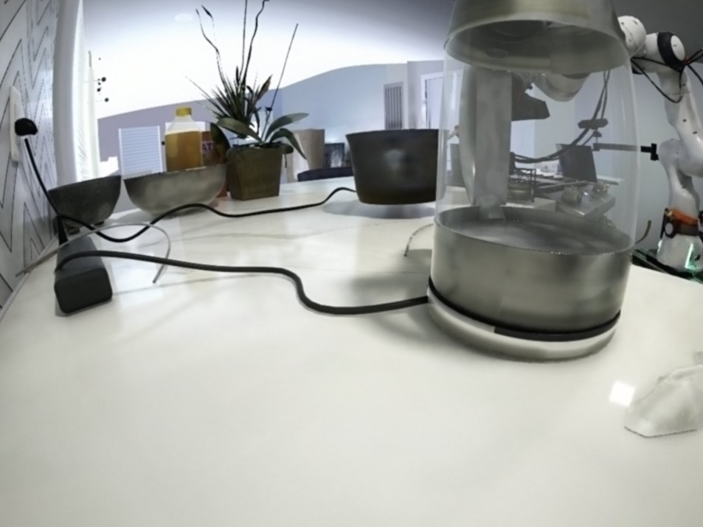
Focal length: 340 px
Q: The potted plant seen at <246, 173> is how far from the camera?
[A] 5.69 m
[B] 3.04 m
[C] 1.62 m
[D] 0.87 m
A: D
Q: Between the glass electric kettle seen at <538, 238> and the metal bowl seen at <192, 183>, how far is it?
[A] 0.71 m
[B] 1.32 m
[C] 0.38 m
[D] 2.47 m
A: A
Q: From the viewpoint of this shot, is the black rectangular block seen at <76, 295> under 0.11 m away?
[A] No
[B] Yes
A: A
Q: So which is further, the spot at pixel <381, 365> or the metal bowl seen at <192, 183>?
[A] the metal bowl seen at <192, 183>
[B] the spot at pixel <381, 365>
A: A
Q: What's the z-distance of the spot at pixel <37, 136> from the camera?
[A] 0.51 m
[B] 1.30 m
[C] 2.08 m
[D] 0.82 m
A: A
Q: How far off is the potted plant seen at <246, 173> from the spot at pixel <196, 503>?
[A] 1.30 m
[B] 0.86 m
[C] 0.57 m
[D] 1.97 m
A: B
Q: I'd like the distance from the camera to the glass electric kettle seen at <538, 238>.
[A] 0.16 m
[B] 0.28 m
A: A
Q: i need the depth for the spot at pixel <625, 396>
[A] 0.58 m
[B] 0.14 m
[C] 0.28 m
[D] 1.20 m
A: B
